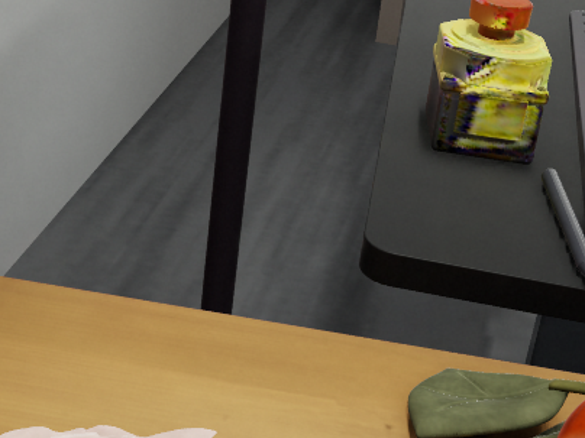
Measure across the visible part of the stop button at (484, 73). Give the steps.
Physical size: about 7.7 cm
Endpoints: (433, 67), (547, 81)
Size in the image = sqrt((547 - 433)^2 + (81 - 67)^2) = 115 px
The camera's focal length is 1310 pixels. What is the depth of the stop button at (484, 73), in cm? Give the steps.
Distance from the camera = focal length * physical size / size in the image = 1310 * 7.7 / 115 = 87.7 cm
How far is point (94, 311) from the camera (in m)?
0.728
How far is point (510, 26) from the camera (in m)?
0.850
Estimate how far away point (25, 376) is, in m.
0.668
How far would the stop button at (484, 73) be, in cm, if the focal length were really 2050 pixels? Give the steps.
Distance from the camera = focal length * physical size / size in the image = 2050 * 7.7 / 115 = 137.3 cm
